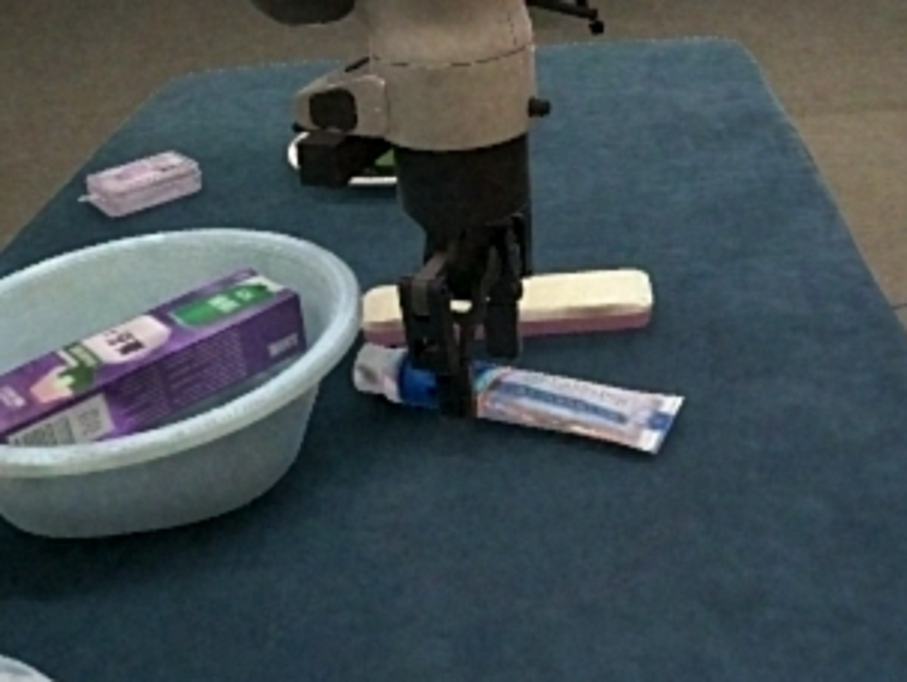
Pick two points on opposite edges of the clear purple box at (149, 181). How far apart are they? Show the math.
Actual span ≈ 10.0 cm
Endpoints: (87, 200), (197, 167)
Span in the image = √((197 − 87)² + (200 − 167)²) = 115 px
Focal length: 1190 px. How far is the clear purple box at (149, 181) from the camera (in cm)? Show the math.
Distance from the camera = focal length × actual span ÷ span in the image = 1190 × 10.0 ÷ 115 = 103.5 cm
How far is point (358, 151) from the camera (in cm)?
66.0
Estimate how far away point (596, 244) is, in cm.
92.9
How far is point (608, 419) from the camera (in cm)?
68.1
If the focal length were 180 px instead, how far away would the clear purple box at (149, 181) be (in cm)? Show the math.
Distance from the camera = focal length × actual span ÷ span in the image = 180 × 10.0 ÷ 115 = 15.7 cm
